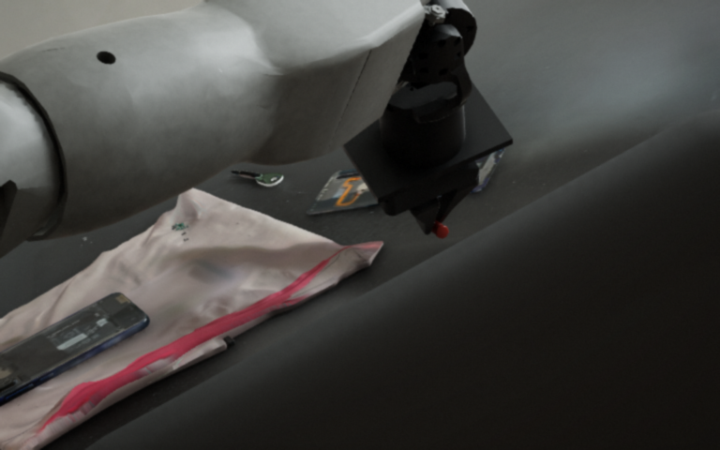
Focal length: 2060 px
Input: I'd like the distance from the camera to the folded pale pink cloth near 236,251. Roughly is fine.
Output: 164 cm
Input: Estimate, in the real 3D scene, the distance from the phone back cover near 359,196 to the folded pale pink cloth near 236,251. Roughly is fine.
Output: 11 cm
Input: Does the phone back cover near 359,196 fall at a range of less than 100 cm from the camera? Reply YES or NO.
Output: NO
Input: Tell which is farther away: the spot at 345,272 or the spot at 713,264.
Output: the spot at 345,272
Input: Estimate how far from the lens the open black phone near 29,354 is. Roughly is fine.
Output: 158 cm
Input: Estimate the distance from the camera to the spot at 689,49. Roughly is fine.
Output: 171 cm
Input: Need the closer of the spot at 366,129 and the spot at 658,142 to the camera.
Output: the spot at 658,142
